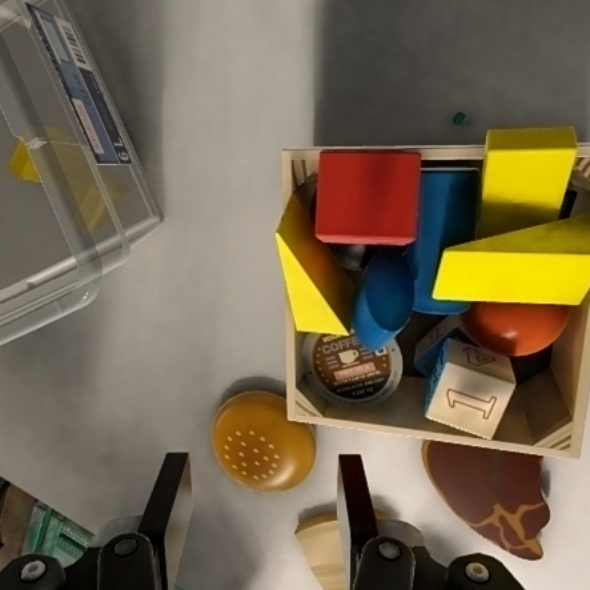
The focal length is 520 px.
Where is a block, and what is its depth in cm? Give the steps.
Location: (461, 389)
Edges: (456, 428), (484, 349)
Apparent size = sqrt((484 - 456)**2 + (428 - 349)**2) = 84 px
Actual size ~ 4.0 cm
Depth = focal length * actual size / apparent size = 520 * 4.0 / 84 = 24.8 cm
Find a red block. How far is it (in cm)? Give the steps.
Location: (348, 207)
Edges: (317, 194), (418, 199)
Apparent size = sqrt((418 - 317)**2 + (199 - 194)**2) = 101 px
Actual size ~ 3.9 cm
Depth = focal length * actual size / apparent size = 520 * 3.9 / 101 = 20.1 cm
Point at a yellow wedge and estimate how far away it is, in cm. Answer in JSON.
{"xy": [512, 261], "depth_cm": 19.7}
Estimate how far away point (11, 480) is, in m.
0.427
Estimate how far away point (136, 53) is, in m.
0.297
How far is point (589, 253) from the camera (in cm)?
19.1
